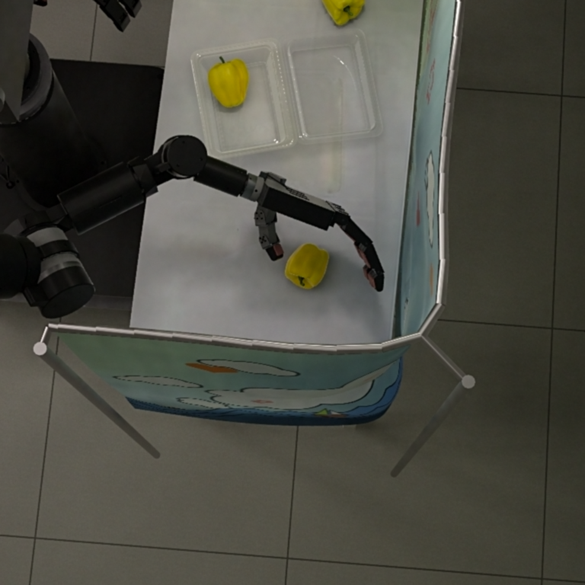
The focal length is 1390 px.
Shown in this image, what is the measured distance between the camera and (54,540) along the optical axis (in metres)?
3.287

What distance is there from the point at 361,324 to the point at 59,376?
102.1 cm

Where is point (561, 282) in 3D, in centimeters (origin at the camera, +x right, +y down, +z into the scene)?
(66.2, -2.5, 340.9)

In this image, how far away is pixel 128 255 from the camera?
302.3cm

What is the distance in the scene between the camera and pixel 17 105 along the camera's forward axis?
2.230 metres

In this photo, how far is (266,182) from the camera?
245.4 centimetres

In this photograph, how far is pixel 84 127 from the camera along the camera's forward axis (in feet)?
10.118

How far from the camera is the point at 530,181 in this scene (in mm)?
3463

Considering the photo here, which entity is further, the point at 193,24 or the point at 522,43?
the point at 522,43

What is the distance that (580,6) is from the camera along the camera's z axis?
11.677 feet

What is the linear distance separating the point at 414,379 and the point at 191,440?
55.8cm

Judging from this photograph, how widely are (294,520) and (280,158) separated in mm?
994

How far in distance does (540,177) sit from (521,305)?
33.1cm

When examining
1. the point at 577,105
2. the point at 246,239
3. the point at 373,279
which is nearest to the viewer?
the point at 373,279

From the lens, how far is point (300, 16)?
2.769 m

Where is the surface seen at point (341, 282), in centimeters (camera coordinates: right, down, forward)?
(9.4, -2.0, 265.5)

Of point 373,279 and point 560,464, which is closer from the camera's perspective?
point 373,279
